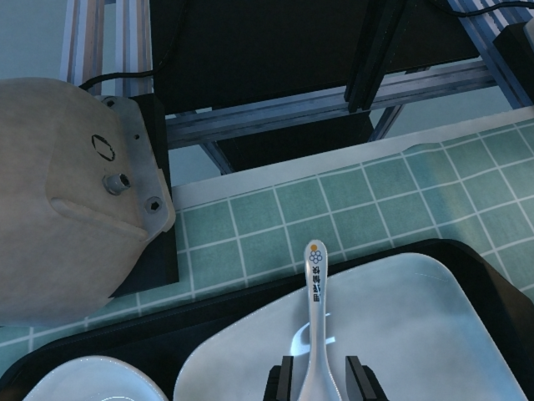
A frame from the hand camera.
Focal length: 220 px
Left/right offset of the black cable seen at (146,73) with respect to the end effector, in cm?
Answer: 21.8 to the left
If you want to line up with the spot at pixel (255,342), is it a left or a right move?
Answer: left
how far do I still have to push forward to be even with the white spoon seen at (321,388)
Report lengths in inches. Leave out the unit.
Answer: 1.7
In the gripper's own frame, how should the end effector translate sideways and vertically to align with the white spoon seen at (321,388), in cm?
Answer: 0.5 to the right; 3.5 down
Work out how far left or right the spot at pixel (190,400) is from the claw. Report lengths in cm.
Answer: 9.1 to the left
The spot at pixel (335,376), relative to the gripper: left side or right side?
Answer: right
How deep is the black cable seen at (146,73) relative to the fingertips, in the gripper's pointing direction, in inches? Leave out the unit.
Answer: 5.3
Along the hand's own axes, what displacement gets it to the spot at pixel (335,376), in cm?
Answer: 1.6 to the right; 2.8 down; 4.5 forward
